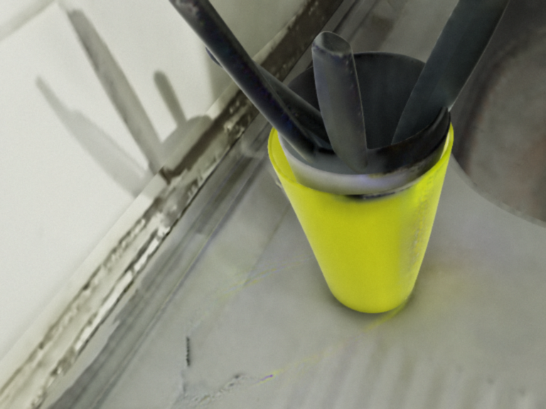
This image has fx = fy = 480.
Please report the distance between the lens and the yellow cup located at (340, 233). In centimetres, please. Tell me briefly.

Roughly 20.2 cm from the viewpoint.

Which object, the long utensil located at (235, 52) or the point at (540, 152), has more distance to the camera? Tell me briefly.

The point at (540, 152) is the farther one.

Looking from the camera, how much further away is the point at (442, 371) than the point at (290, 194)? In centimetres, please. Tell me briefly.

3.7 cm farther.

